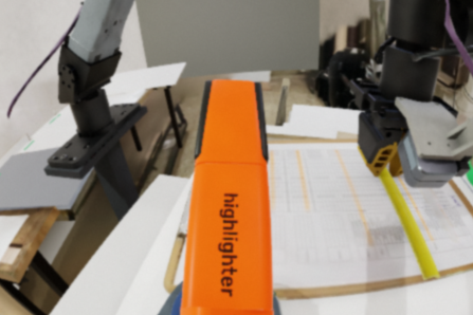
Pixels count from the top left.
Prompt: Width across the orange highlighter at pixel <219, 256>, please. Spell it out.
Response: Two centimetres

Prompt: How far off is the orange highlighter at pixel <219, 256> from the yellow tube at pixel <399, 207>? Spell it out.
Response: Twenty-three centimetres

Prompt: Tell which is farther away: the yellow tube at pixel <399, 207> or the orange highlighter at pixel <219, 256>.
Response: The yellow tube

